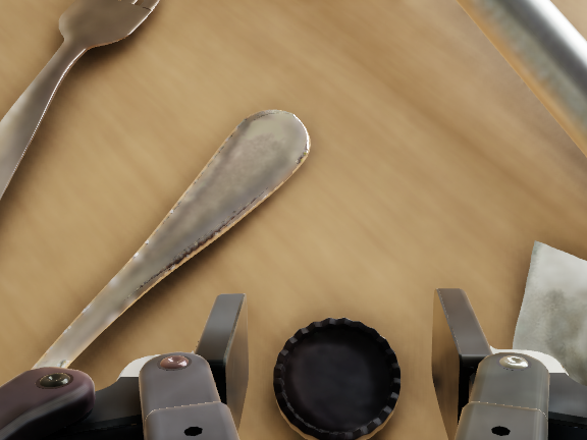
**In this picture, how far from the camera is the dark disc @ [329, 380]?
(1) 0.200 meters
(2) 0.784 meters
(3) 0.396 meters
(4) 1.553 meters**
1

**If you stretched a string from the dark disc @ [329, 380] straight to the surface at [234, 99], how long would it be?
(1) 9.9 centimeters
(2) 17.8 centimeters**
1

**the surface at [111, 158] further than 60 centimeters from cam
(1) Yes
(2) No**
2

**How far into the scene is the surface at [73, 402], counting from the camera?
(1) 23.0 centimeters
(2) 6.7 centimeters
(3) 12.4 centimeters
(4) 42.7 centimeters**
3

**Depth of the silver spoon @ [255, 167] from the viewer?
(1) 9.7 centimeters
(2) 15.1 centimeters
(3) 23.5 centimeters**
3

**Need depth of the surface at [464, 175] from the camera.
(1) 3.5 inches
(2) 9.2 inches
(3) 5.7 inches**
2

